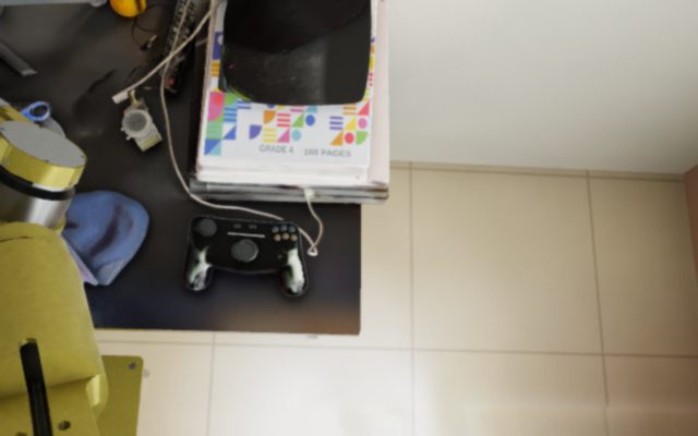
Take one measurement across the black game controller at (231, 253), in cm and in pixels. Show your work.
True size ≈ 15.2 cm
Edges: (186, 250), (304, 258)
Apparent size = √((304 - 186)² + (258 - 250)²) = 118 px
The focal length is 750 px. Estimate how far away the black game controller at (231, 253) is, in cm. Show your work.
Distance from the camera = focal length × true size / apparent size = 750 × 15.2 / 118 = 96.6 cm
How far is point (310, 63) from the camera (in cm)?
96.7
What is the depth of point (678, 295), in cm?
184.5
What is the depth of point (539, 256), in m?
1.84
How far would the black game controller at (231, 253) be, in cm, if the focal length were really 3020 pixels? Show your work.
Distance from the camera = focal length × true size / apparent size = 3020 × 15.2 / 118 = 389.0 cm
